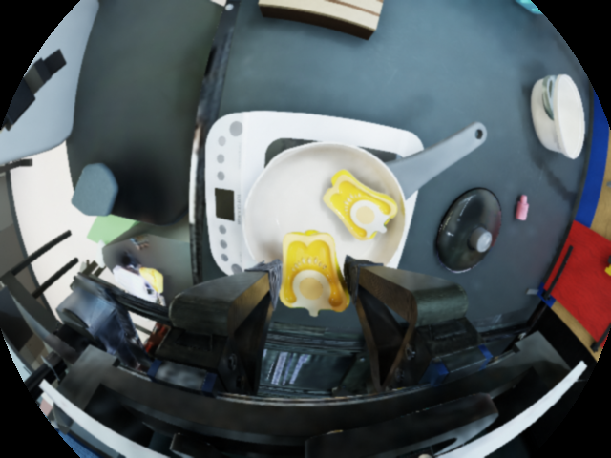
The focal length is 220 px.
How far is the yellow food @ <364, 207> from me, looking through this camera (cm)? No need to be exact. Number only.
15

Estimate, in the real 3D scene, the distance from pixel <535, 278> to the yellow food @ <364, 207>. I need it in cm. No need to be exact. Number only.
46

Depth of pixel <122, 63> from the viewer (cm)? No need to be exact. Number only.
28

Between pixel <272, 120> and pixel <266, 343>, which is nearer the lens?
pixel <272, 120>

